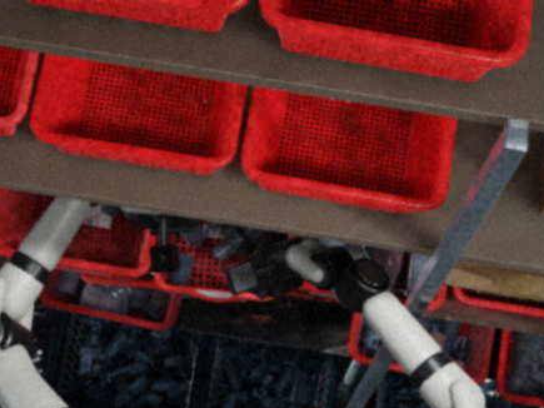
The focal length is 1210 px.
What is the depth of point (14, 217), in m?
2.104
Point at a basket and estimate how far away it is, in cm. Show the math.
Location: (418, 185)
Edges: (244, 136), (451, 169)
Apparent span = sqrt((451 - 244)**2 + (169 - 136)**2) = 210 px
True span ~ 28.4 cm
Distance = focal length * true span / apparent span = 1210 * 28.4 / 210 = 163.6 cm
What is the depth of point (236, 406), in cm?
293.4
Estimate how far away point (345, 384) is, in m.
2.798
